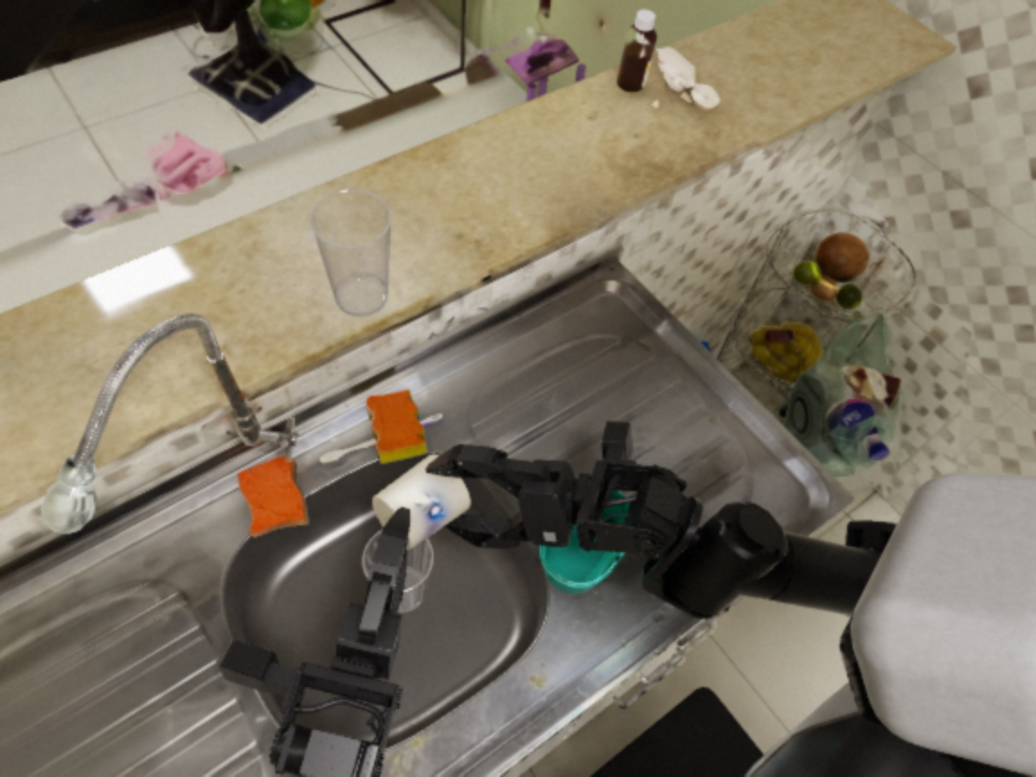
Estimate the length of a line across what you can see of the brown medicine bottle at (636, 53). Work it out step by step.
Actual size ≈ 9.4 cm
Opposite edges: (627, 91), (642, 30)
Size in pixels = √((642 − 627)² + (91 − 30)²) = 63 px
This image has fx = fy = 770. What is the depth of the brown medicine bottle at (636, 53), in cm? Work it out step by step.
Depth = focal length × actual size / size in pixels = 770 × 9.4 / 63 = 114.9 cm
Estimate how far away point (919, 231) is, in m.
1.595
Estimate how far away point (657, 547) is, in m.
0.772
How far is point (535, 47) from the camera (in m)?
2.261
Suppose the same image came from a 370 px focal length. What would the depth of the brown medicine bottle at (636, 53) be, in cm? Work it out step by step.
Depth = focal length × actual size / size in pixels = 370 × 9.4 / 63 = 55.2 cm
